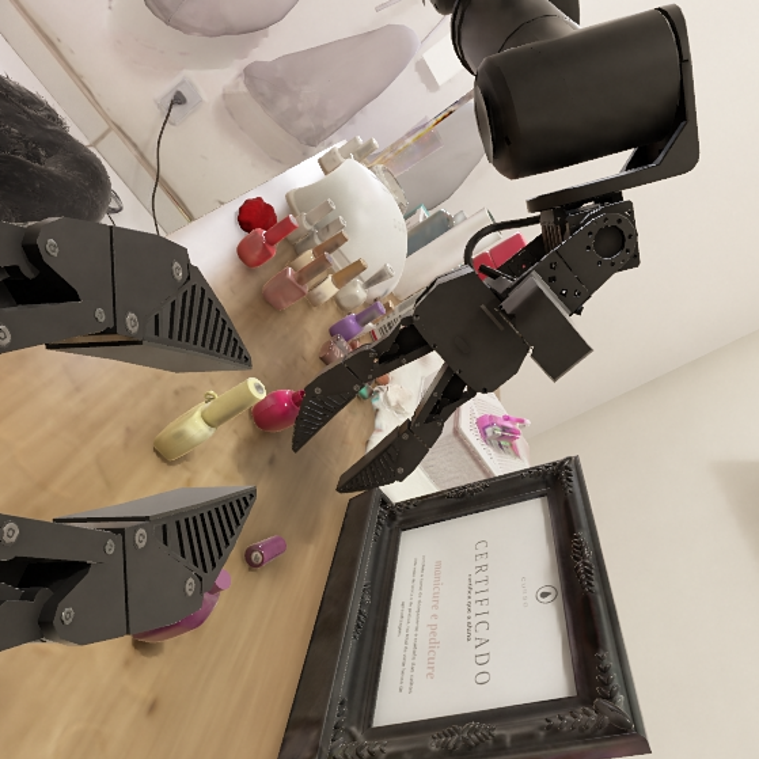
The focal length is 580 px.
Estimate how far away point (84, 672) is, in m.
0.295
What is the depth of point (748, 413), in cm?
152.8
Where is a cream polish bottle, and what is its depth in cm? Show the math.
Pixel: (317, 298)
Edges: (309, 301), (362, 259)
Apparent size = √((362 − 309)² + (301 − 259)²) = 68 px
True size ≈ 7.9 cm
Depth = focal length × true size / apparent size = 580 × 7.9 / 68 = 67.4 cm
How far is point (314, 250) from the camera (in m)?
0.671
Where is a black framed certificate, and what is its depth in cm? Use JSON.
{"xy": [513, 676], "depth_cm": 37.8}
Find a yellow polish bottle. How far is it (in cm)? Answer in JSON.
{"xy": [179, 444], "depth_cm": 38.8}
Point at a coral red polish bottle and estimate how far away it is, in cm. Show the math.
Pixel: (246, 250)
Edges: (243, 262), (290, 214)
Apparent size = √((290 − 243)² + (262 − 214)²) = 67 px
True size ≈ 7.0 cm
Depth = focal length × true size / apparent size = 580 × 7.0 / 67 = 60.6 cm
